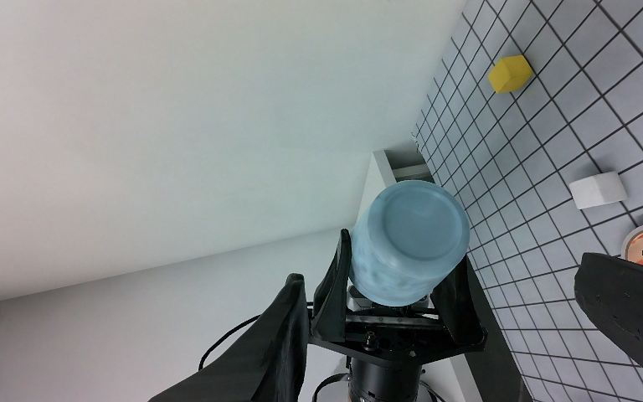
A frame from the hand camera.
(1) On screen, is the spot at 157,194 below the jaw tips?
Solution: No.
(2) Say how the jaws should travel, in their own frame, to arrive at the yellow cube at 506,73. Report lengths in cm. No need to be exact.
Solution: 20 centimetres right; 11 centimetres up; 33 centimetres forward.
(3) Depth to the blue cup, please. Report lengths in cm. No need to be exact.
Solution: 16 centimetres.
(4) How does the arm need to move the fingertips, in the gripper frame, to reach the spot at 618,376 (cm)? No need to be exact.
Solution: 32 centimetres right; 25 centimetres down; 19 centimetres forward.
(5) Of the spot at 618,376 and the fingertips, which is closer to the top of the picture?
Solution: The fingertips.
